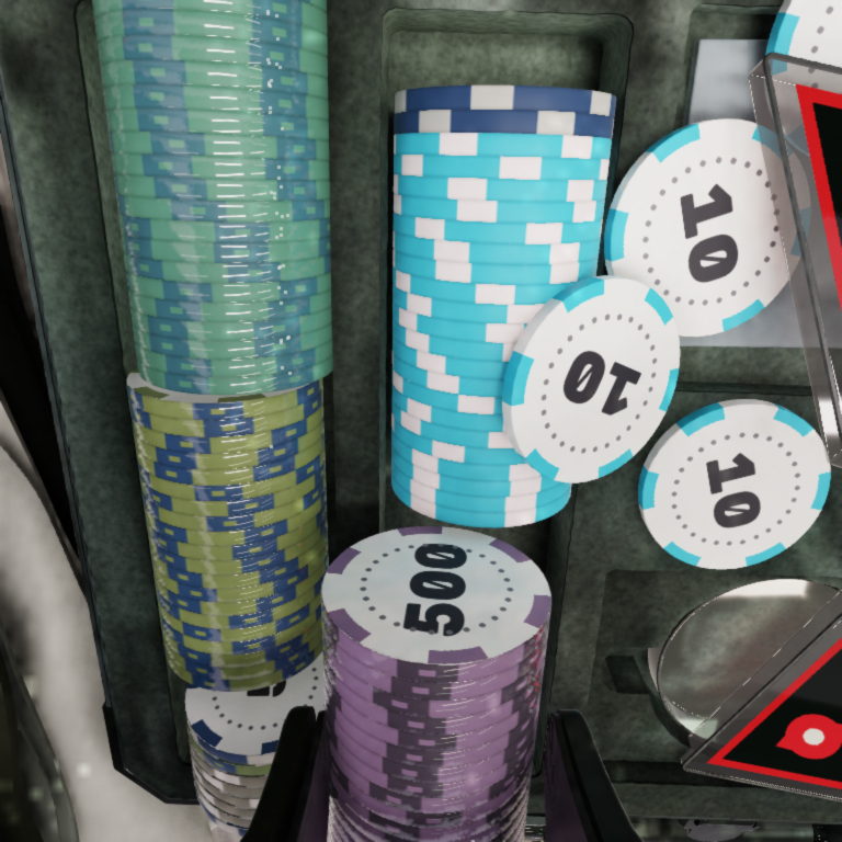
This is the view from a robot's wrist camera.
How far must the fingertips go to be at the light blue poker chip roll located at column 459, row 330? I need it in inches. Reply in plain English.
Straight-line range from the fingertips to the light blue poker chip roll located at column 459, row 330: 3.3 inches.

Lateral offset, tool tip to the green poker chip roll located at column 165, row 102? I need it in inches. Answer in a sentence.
The TCP must translate sideways to align with the green poker chip roll located at column 165, row 102, by 1.6 inches left.

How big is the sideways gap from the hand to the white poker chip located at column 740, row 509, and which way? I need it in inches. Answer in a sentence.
The lateral offset of the white poker chip located at column 740, row 509 from the gripper fingertips is 2.6 inches right.

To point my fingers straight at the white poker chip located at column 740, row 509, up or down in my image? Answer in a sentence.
In this camera frame, the fingers aim at the white poker chip located at column 740, row 509 once they move up.

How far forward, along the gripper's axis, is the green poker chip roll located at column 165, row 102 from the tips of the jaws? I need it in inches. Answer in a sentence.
Only counting the approach direction, the green poker chip roll located at column 165, row 102 is forward of the fingertip plane by 0.4 inches.

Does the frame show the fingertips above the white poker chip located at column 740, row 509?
No.

